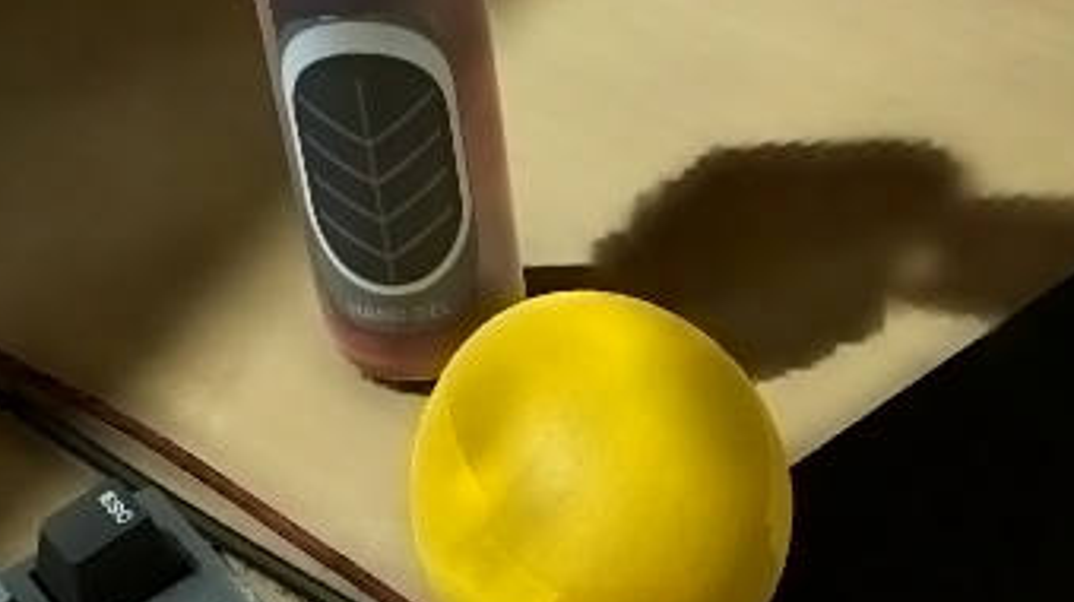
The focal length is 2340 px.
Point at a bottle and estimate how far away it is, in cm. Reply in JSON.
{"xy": [375, 11], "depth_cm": 39.7}
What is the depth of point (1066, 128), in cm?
50.1
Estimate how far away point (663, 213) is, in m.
0.49
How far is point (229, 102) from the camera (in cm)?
53.9
